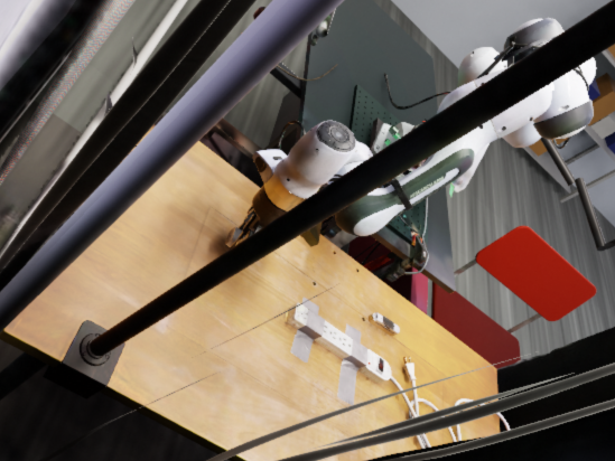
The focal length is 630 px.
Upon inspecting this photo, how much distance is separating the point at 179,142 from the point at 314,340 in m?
0.895

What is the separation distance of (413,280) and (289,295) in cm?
62.8

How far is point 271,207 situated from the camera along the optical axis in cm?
116.6

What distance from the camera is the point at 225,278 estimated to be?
2.617 feet

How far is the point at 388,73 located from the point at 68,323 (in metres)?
1.381

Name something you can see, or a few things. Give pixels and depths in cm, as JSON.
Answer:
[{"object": "duct tape", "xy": [352, 360], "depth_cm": 137.2}]

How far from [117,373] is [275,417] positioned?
0.321 meters

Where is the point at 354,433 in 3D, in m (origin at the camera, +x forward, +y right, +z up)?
(1.298, 0.096, -0.416)

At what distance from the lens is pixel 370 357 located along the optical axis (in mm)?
1399

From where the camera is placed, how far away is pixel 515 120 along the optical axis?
105.8cm

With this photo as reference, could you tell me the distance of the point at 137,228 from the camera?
3.809ft

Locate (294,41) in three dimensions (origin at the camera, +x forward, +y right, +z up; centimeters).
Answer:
(43.6, -0.9, 13.0)

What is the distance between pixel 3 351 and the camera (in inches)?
64.85

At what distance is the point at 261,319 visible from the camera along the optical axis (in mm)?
1269

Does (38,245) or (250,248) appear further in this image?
(38,245)

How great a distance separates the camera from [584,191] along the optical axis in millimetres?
1734

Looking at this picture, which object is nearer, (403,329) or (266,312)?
(266,312)

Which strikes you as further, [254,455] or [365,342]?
[365,342]
